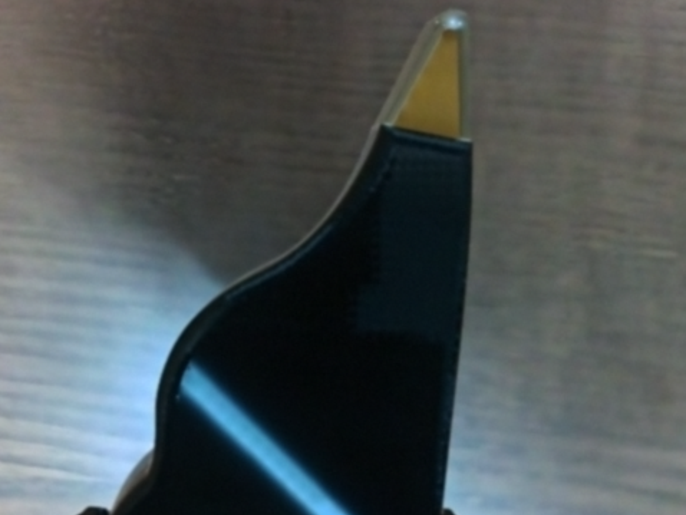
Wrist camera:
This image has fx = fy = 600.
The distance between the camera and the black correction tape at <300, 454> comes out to 7 centimeters.
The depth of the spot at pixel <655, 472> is 18 centimeters.
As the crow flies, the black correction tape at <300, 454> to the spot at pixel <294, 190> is 10 centimeters.
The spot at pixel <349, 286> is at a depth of 7 centimeters.
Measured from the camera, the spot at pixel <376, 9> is 15 centimeters away.
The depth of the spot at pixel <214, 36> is 15 centimeters.
